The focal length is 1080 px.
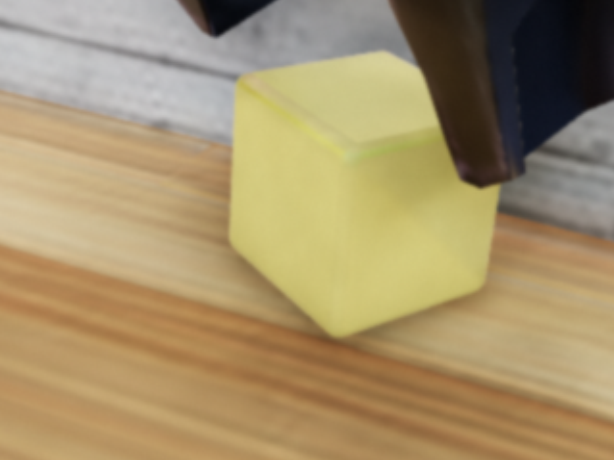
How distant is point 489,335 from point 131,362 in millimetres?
50

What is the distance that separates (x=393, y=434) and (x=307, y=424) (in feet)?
0.036

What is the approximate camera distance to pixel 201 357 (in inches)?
5.82

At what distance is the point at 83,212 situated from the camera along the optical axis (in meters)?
0.180

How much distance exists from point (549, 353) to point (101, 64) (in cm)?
10.6

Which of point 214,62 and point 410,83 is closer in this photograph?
point 410,83

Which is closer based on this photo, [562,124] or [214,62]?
[562,124]

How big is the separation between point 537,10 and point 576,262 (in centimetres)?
6.5

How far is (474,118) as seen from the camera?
119 millimetres

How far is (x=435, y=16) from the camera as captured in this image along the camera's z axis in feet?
0.358

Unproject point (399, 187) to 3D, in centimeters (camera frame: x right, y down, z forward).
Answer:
(1.2, -0.6, 14.5)

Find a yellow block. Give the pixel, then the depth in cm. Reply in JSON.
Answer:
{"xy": [310, 208], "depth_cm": 14.8}

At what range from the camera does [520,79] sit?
0.416ft

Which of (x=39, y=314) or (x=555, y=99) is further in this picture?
(x=39, y=314)

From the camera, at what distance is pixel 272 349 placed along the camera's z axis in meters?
0.150

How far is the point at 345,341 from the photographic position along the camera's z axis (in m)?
0.153

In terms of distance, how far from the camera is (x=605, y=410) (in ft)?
0.466

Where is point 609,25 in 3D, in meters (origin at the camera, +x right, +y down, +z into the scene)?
(0.036, -0.024, 0.124)
